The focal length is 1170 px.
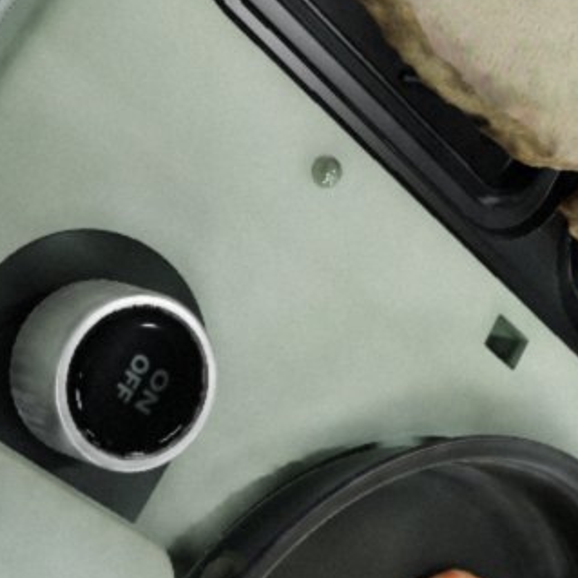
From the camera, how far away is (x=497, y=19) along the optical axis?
0.25m

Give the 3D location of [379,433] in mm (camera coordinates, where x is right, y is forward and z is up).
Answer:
(20, 259, -32)

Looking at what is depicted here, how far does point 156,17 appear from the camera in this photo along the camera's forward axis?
220 millimetres

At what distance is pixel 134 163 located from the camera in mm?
220

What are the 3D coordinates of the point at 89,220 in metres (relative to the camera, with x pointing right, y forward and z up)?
(-0.036, 0.216, 0.012)

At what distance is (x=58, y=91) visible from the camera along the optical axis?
21.1 centimetres

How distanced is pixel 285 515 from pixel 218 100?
8.4 centimetres

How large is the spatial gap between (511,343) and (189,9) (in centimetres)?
11.7

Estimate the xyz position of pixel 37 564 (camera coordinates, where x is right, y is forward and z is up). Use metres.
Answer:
(-0.038, 0.174, -0.041)

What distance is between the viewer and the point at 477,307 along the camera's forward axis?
273mm

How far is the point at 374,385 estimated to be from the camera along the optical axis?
25.7 centimetres

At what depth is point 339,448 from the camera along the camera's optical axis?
0.25 meters

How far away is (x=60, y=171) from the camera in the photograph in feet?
0.70

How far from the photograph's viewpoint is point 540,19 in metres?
0.26
